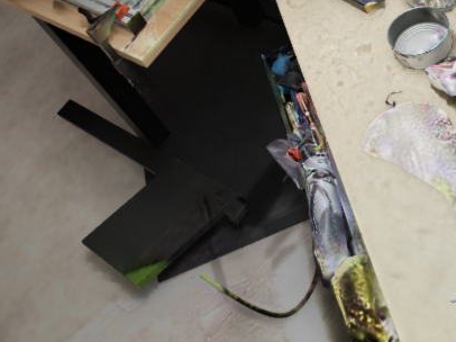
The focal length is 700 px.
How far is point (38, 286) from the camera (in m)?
2.19
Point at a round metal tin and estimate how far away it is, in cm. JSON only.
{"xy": [432, 43], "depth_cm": 98.4}
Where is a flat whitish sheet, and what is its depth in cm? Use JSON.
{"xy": [428, 143], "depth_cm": 88.2}
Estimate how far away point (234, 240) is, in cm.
200.8
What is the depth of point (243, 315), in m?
1.86
